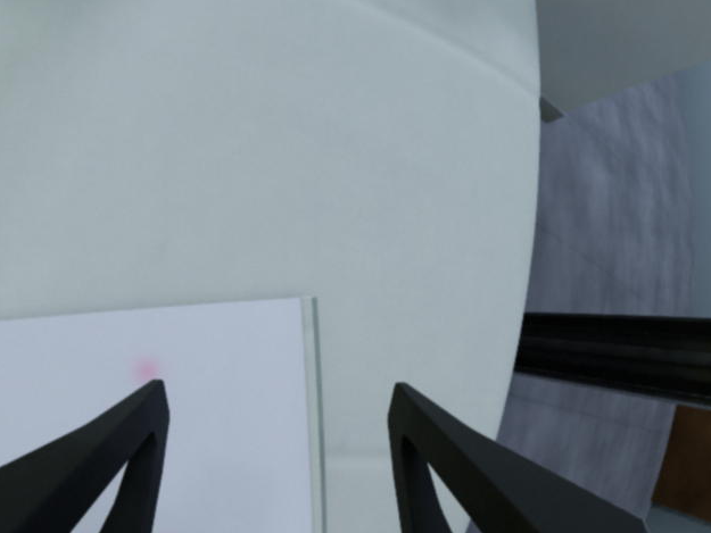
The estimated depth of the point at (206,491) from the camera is 193 mm.
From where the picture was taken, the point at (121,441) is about 69 mm away.
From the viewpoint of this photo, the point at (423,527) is 88 mm away.
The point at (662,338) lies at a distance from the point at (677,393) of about 74 mm.
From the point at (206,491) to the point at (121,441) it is 153 mm.
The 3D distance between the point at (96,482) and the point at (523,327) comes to 711 mm.
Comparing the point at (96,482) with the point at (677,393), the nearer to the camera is the point at (96,482).
